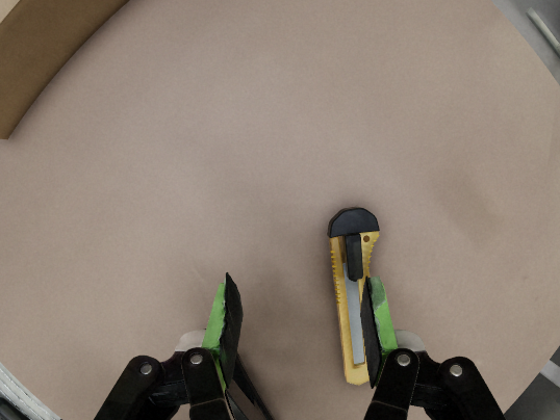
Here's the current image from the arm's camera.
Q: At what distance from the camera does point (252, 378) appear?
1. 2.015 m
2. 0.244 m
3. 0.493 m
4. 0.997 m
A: 2. 0.244 m
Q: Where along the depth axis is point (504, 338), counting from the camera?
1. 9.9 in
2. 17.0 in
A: 1. 9.9 in
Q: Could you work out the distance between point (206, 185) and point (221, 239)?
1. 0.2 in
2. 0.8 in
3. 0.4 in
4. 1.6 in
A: 4. 1.6 in
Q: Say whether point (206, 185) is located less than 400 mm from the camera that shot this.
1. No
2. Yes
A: 2. Yes
